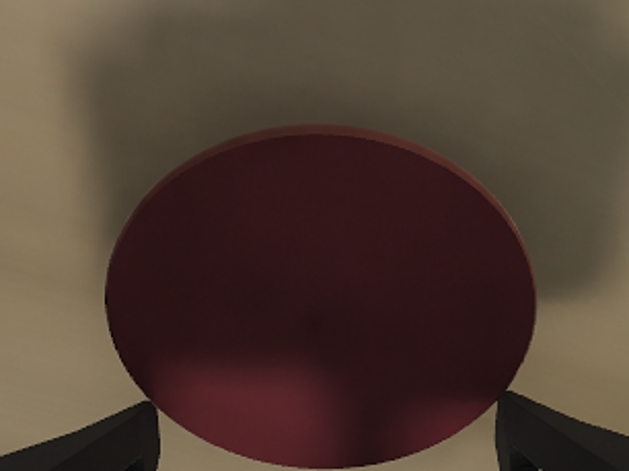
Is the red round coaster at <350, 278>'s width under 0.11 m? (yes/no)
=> Yes.
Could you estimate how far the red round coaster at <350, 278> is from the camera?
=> 6.0 in.
